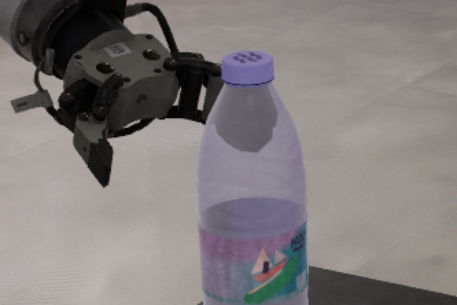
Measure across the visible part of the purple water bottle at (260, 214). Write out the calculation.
Physical size ≈ 7.0 cm
Opposite edges: (199, 216), (307, 213)
Size in the image = √((307 - 199)² + (216 - 213)²) = 108 px
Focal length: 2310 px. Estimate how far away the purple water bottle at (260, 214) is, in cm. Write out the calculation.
Depth = focal length × physical size / size in the image = 2310 × 7.0 / 108 = 149.7 cm
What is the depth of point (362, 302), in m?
1.593
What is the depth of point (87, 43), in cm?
160.9
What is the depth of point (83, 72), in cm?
159.3
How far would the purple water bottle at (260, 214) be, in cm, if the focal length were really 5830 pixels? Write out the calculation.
Depth = focal length × physical size / size in the image = 5830 × 7.0 / 108 = 377.9 cm
